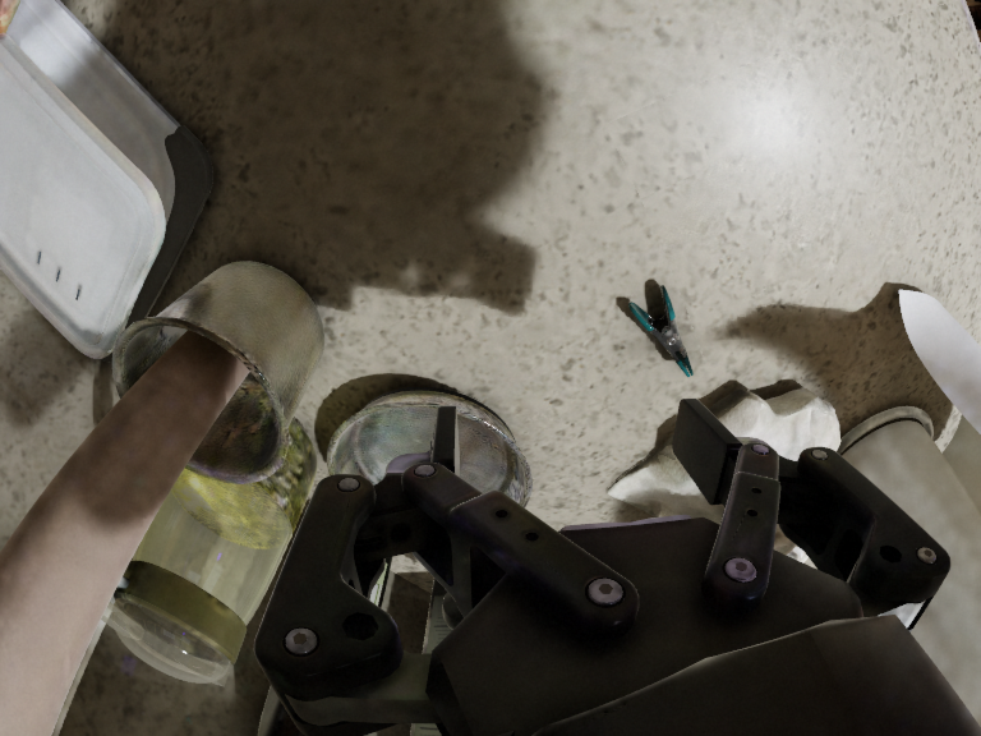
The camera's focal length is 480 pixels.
Prompt: What is the forward (approach-axis) distance from the jaw tips to the plastic container at (x=166, y=145)? In meters, please. No need to be exact. Leave out the unit.
Response: 0.08

Prompt: What is the forward (approach-axis) distance from the jaw tips to the small clip at (x=668, y=339)? In meters, please. No need to be exact. Leave out the unit.
Response: 0.07

Prompt: What is the forward (approach-axis) distance from the jaw tips to the spot at pixel (x=391, y=226)? In meters, please. No need to be exact. Leave out the unit.
Response: 0.09

Prompt: What is the forward (approach-axis) distance from the jaw tips to the spot at pixel (x=827, y=26)? In meters, please. No need to be exact. Leave out the unit.
Response: 0.03

